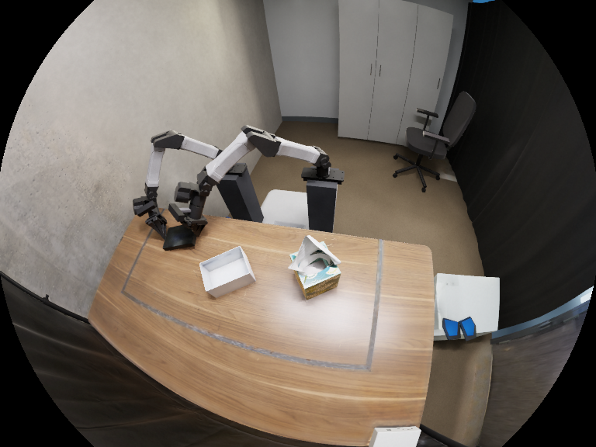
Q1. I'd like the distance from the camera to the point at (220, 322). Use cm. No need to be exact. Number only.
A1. 61

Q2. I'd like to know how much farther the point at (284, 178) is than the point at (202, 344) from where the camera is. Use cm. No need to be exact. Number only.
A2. 170

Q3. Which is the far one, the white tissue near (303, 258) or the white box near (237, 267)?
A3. white box

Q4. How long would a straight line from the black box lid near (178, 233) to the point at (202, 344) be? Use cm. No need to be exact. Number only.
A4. 48

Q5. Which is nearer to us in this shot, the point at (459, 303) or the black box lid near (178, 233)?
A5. black box lid near (178, 233)

